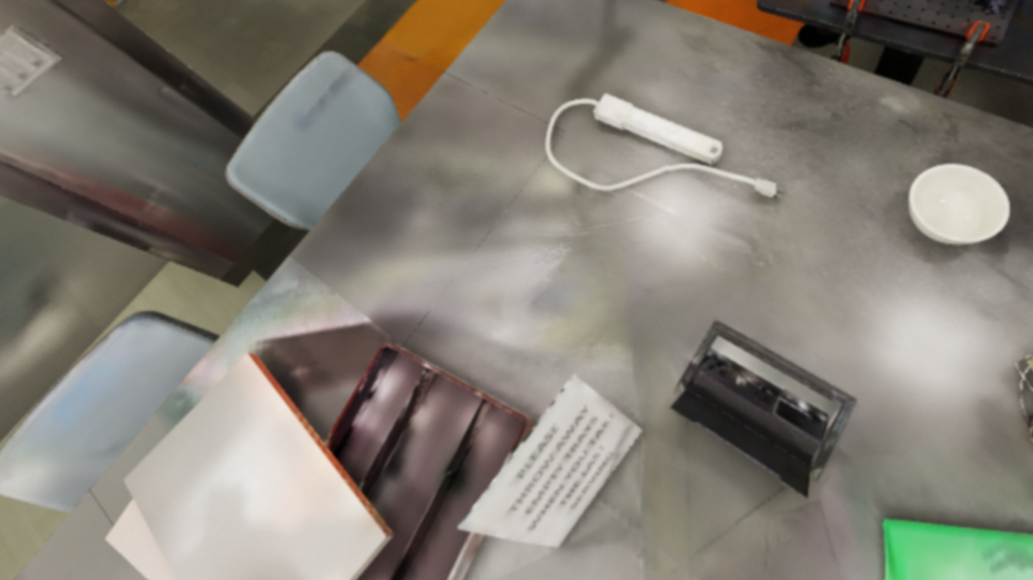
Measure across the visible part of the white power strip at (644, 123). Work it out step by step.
Actual size ≈ 26.0 cm
Opposite edges: (597, 105), (721, 154)
Size in pixels = √((721 - 597)² + (154 - 105)²) = 133 px
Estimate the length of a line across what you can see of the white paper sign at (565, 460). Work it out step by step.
Actual size ≈ 20.7 cm
Opposite edges: (506, 539), (609, 403)
Size in pixels = √((609 - 506)² + (539 - 403)²) = 171 px
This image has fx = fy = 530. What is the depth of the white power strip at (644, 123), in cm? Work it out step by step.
Distance from the camera = focal length × actual size / size in pixels = 530 × 26.0 / 133 = 103.6 cm
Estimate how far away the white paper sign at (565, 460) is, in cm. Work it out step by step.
Distance from the camera = focal length × actual size / size in pixels = 530 × 20.7 / 171 = 64.2 cm
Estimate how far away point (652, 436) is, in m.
0.809
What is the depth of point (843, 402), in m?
0.777
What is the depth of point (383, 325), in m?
0.978
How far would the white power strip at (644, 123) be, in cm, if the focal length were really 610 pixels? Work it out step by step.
Distance from the camera = focal length × actual size / size in pixels = 610 × 26.0 / 133 = 119.2 cm
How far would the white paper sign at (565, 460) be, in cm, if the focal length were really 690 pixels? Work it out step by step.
Distance from the camera = focal length × actual size / size in pixels = 690 × 20.7 / 171 = 83.5 cm
